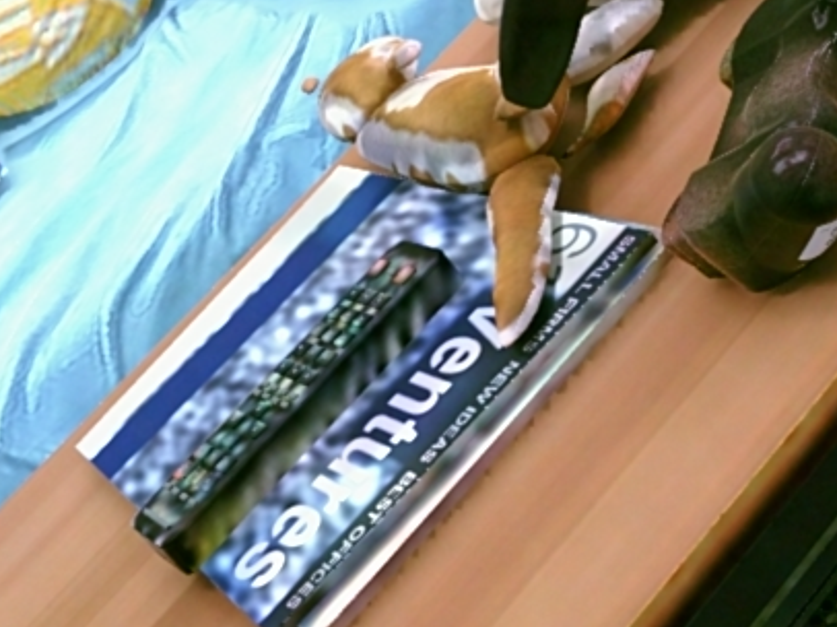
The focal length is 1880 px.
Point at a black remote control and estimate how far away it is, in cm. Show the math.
Position in the image: (219, 469)
Edges: (156, 552), (440, 249)
Span in pixels = √((440 - 156)² + (552 - 249)²) = 415 px
Actual span ≈ 16.7 cm
Distance = focal length × actual span / span in pixels = 1880 × 16.7 / 415 = 75.7 cm
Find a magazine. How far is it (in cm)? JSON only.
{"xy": [450, 481], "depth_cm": 68.0}
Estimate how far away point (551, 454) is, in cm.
66.4
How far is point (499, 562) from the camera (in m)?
0.64
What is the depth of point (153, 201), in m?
1.26
